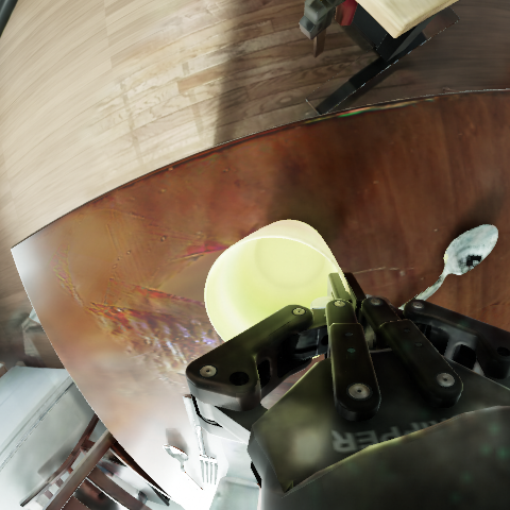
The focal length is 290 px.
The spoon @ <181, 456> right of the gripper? nope
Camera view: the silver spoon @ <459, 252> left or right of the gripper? Going by the photo, right.
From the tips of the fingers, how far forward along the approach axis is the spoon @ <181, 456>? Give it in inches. It's 3.3 inches.
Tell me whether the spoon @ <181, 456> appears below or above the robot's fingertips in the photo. The spoon @ <181, 456> appears below the robot's fingertips in the photo.
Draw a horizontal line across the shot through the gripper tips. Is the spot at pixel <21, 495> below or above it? The spot at pixel <21, 495> appears below the gripper tips in the shot.
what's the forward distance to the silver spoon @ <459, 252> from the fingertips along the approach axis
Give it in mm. 52 millimeters or so.
